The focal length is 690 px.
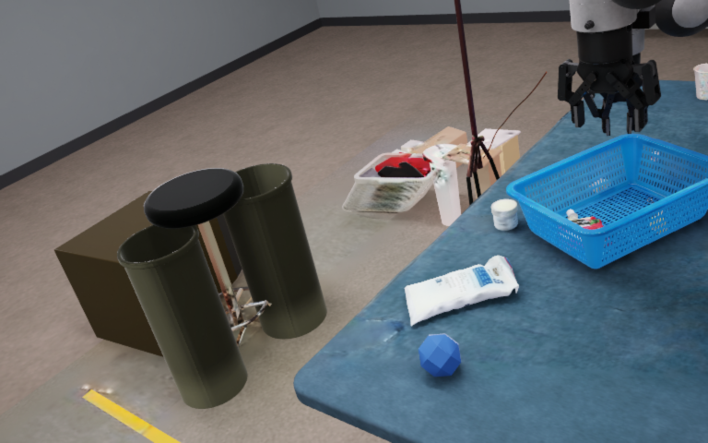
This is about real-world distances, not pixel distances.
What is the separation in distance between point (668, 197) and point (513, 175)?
45.6 centimetres

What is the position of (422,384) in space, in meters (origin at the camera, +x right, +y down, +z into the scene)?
(0.109, 0.258, 1.098)

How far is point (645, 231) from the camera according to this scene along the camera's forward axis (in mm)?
1260

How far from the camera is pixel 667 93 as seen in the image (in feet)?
6.103

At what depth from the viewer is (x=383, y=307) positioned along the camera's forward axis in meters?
1.295

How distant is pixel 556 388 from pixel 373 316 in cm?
36.8

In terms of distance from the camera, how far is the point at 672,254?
4.116 feet

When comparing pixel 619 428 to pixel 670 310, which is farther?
pixel 670 310

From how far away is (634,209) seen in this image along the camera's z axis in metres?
1.401

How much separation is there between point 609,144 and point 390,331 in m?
0.630

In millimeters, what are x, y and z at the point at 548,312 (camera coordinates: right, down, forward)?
(333, 155, 1186)

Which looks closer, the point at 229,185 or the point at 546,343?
the point at 546,343

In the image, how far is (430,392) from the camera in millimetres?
1079

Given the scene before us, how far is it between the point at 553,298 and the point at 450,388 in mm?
272

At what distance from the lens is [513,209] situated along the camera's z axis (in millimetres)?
1412

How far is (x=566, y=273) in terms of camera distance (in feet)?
4.165

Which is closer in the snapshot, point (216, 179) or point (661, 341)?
point (661, 341)
